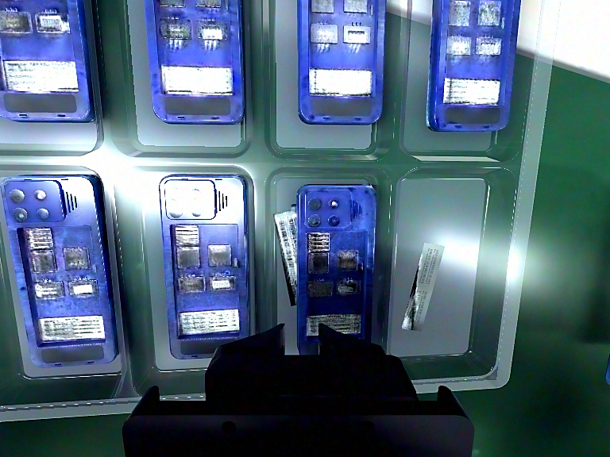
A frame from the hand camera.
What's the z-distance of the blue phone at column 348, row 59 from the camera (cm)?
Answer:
22 centimetres
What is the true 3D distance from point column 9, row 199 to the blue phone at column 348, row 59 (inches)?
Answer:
9 inches
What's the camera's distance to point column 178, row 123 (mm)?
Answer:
215 millimetres
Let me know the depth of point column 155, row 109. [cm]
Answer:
20 centimetres
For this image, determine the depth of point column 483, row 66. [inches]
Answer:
9 inches
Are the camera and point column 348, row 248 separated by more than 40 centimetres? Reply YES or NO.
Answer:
NO
